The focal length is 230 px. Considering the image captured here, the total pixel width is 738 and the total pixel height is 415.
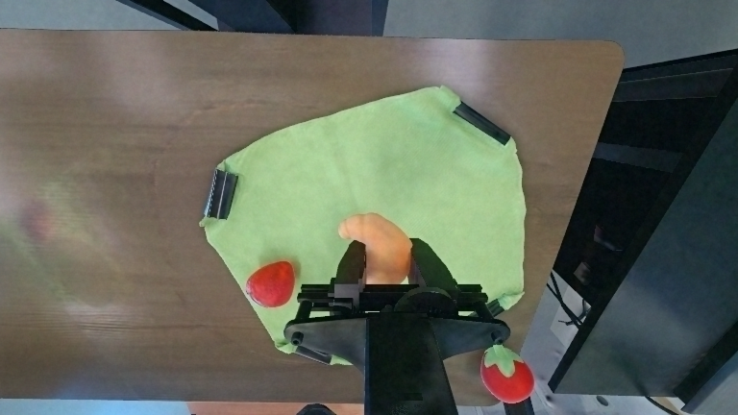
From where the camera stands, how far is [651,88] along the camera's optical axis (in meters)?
0.354

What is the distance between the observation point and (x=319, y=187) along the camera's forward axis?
0.211 meters

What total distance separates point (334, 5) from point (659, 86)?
69.1cm

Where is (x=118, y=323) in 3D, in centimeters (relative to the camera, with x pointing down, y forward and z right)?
(13.8, 27.7, -29.8)

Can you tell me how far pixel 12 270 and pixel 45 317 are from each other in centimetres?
6.7

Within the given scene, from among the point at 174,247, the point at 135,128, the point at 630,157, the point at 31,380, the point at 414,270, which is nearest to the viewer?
the point at 414,270

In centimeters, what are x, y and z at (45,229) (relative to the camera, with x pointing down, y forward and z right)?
(2.1, 23.1, -32.0)

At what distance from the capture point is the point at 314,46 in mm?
173

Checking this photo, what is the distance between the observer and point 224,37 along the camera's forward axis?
0.171m

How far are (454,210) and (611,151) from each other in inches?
17.44

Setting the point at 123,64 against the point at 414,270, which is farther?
the point at 123,64

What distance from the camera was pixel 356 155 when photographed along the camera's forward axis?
0.200 metres

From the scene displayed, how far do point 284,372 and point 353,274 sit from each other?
283mm

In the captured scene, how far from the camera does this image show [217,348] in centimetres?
29.3

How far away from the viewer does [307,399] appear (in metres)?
0.330

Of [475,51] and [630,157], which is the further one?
[630,157]

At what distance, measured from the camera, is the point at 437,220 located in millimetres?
222
